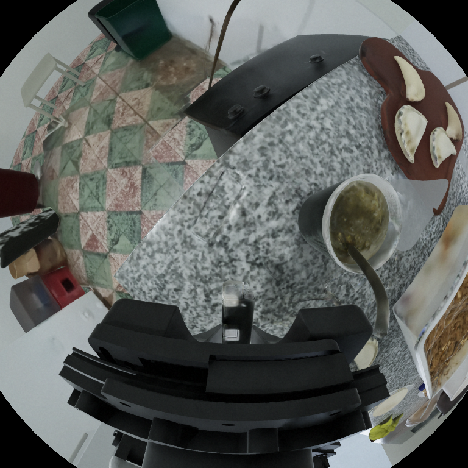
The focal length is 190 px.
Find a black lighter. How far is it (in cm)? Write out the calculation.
Location: (237, 303)
Edge pixels: (221, 312), (254, 312)
Size in the image = 254 − 221 = 33 px
Real size ≈ 2.4 cm
Distance from the camera = focal length × real size ÷ size in the image = 190 × 2.4 ÷ 33 = 13.8 cm
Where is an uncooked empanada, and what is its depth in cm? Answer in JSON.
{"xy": [407, 125], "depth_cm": 14.3}
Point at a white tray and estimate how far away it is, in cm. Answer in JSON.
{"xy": [446, 259], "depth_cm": 15.9}
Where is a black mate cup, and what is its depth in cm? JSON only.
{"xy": [342, 211], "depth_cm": 13.1}
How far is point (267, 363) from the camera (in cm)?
3.2
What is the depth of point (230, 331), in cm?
13.9
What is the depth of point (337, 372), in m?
0.028
